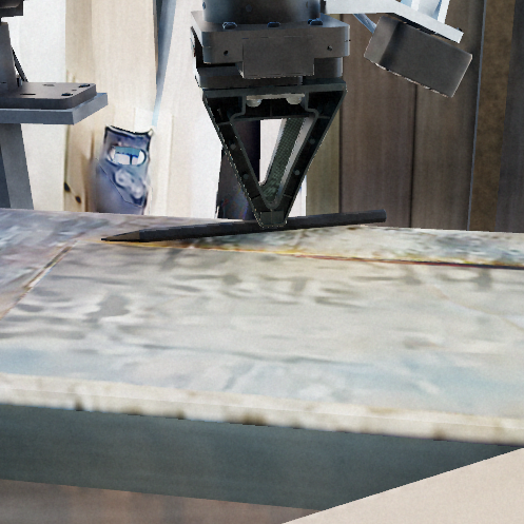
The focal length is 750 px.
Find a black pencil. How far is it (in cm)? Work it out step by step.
Pixel: (231, 229)
Opposite edges: (101, 239), (386, 215)
Apparent size = √((386 − 101)² + (239 − 215)²) = 286 px
Actual size ≈ 15.6 cm
Distance = focal length × actual size ÷ apparent size = 750 × 15.6 ÷ 286 = 40.9 cm
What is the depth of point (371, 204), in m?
2.227
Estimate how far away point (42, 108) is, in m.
0.664
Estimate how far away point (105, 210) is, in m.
1.398
